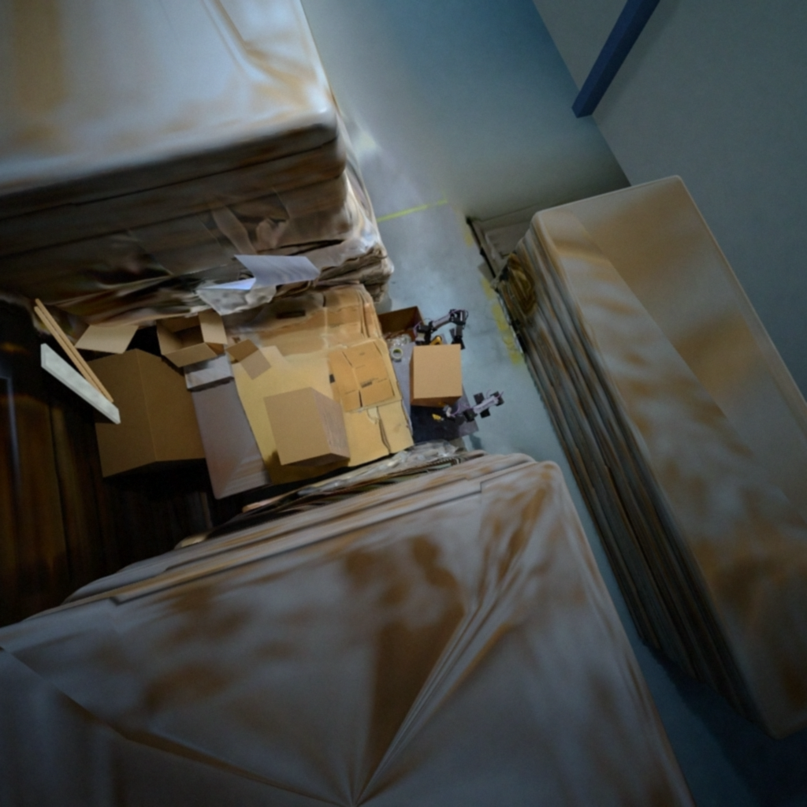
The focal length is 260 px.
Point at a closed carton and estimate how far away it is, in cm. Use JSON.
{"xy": [308, 427], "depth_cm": 140.6}
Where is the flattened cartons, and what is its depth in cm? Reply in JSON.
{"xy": [322, 325], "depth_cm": 205.3}
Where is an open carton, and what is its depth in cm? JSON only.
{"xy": [191, 348], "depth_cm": 175.6}
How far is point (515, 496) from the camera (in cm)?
77.0
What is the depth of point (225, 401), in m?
1.96
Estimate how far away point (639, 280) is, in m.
2.14
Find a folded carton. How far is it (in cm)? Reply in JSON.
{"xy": [365, 378], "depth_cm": 200.0}
